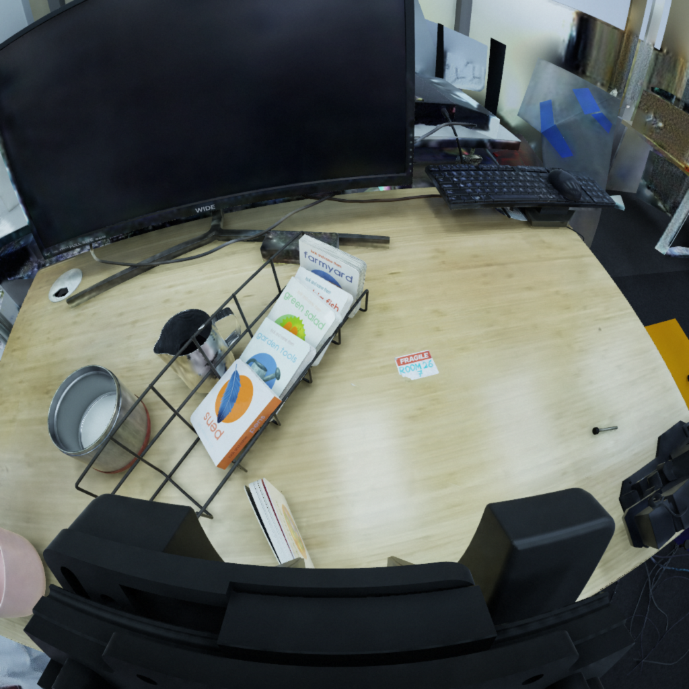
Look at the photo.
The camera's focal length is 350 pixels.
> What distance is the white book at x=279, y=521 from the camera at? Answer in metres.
~0.252 m.
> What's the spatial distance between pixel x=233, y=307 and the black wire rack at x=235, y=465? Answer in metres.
~0.259 m.
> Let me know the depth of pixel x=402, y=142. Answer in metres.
~0.512 m.
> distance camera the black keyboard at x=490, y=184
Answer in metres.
~0.568 m.
